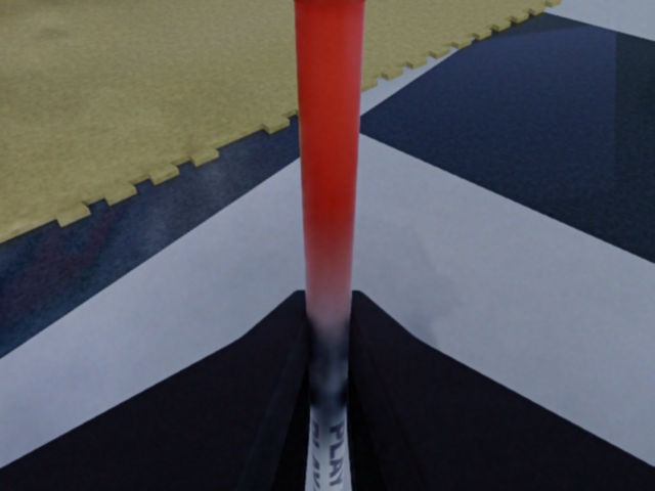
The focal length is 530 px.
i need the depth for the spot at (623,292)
Its depth is about 73 centimetres.
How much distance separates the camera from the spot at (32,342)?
Its depth is about 67 centimetres.
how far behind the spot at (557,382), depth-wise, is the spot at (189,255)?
The spot at (189,255) sits 15 centimetres further back.
